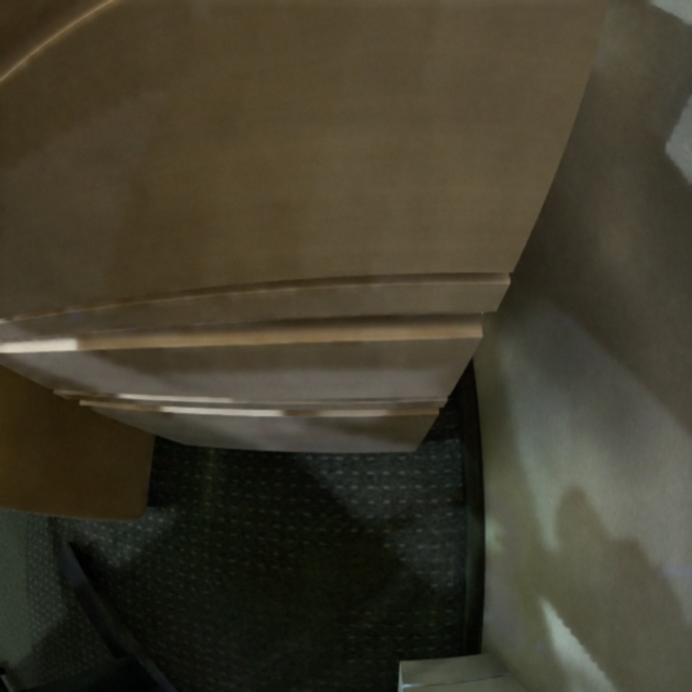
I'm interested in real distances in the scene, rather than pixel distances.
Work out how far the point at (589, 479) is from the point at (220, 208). approx. 26cm
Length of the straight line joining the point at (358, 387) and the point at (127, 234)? approx. 16cm
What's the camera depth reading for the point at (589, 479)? approx. 19cm
